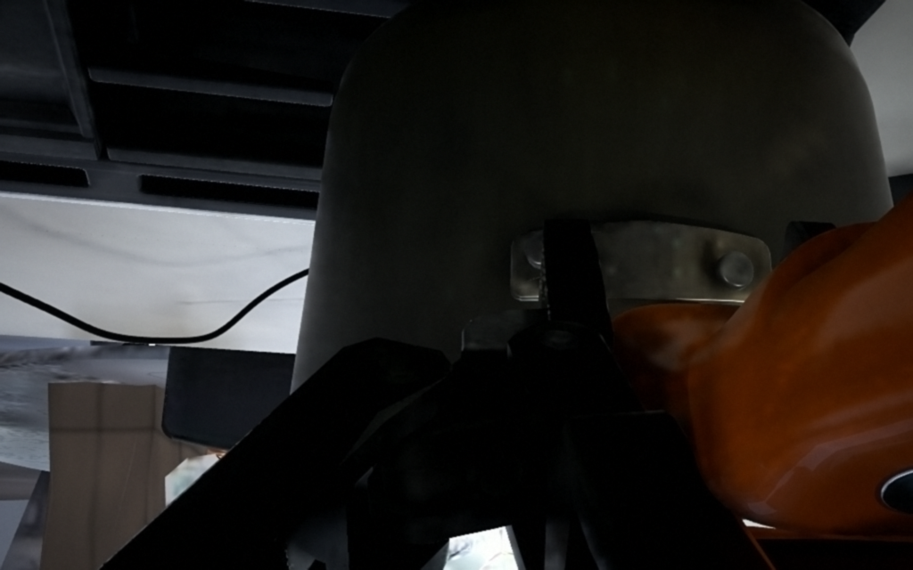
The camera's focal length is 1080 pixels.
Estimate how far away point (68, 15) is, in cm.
35.5
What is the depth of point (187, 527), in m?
0.096
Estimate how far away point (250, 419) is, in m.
0.983
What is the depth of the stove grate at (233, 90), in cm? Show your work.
True span ~ 8.6 cm
Endpoints: (90, 77), (332, 100)
Span in pixels = sqrt((332 - 90)**2 + (100 - 77)**2) = 243 px
Depth = focal length * true span / span in pixels = 1080 * 8.6 / 243 = 38.2 cm
